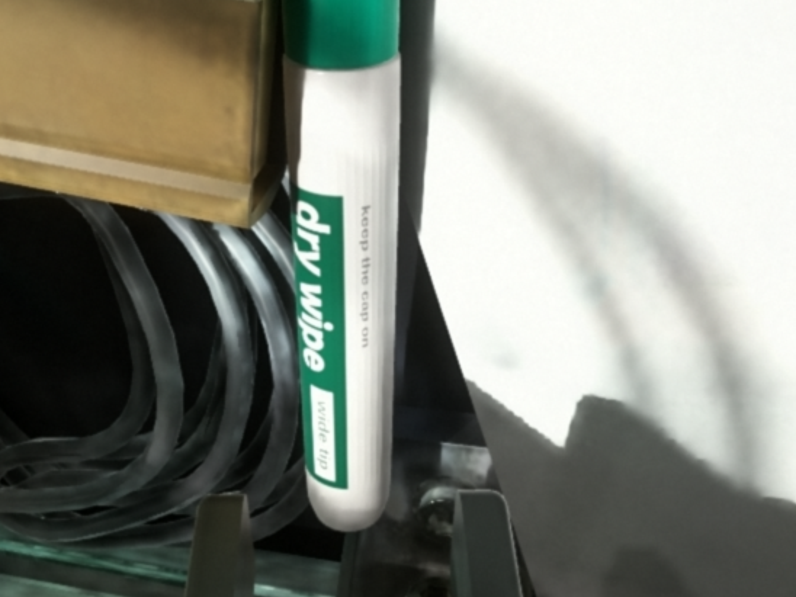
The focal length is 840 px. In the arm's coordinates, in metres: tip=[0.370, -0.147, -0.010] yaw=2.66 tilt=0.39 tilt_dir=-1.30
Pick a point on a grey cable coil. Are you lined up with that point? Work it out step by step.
Grey cable coil: pixel (100, 472)
Spot straight below the gripper: (437, 323)
Gap right in the picture ≈ -0.077 m
Gap up in the picture ≈ -0.040 m
Picture right, in the arm's axes = (cos(yaw), sin(yaw)) = (cos(2.66), sin(2.66)) = (-0.886, 0.463)
Picture up, in the arm's axes = (-sin(yaw), cos(yaw)) = (-0.463, -0.886)
Move = gap right × picture right + gap up × picture up = -0.077 × (-0.886, 0.463) + (-0.040) × (-0.463, -0.886) = (0.087, 0.000) m
Target = tip + move = (0.370, -0.147) + (0.087, 0.000) = (0.457, -0.147) m
Length of the move = √(0.087² + 0.000²) = 0.087 m
Lined up (within 0.02 m)? 0.087 ≥ 0.02, so no
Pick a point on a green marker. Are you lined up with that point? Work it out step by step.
Green marker: pixel (344, 459)
Spot straight below the gripper: (437, 323)
Gap right in the picture ≈ -0.010 m
Gap up in the picture ≈ -0.011 m
Picture right, in the arm's axes = (cos(yaw), sin(yaw)) = (cos(2.66), sin(2.66)) = (-0.886, 0.463)
Picture up, in the arm's axes = (-sin(yaw), cos(yaw)) = (-0.463, -0.886)
Move = gap right × picture right + gap up × picture up = -0.010 × (-0.886, 0.463) + (-0.011) × (-0.463, -0.886) = (0.014, 0.005) m
Target = tip + move = (0.370, -0.147) + (0.014, 0.005) = (0.384, -0.142) m
Length of the move = √(0.014² + 0.005²) = 0.015 m
Lined up (within 0.02 m)? 0.015 < 0.02, so yes
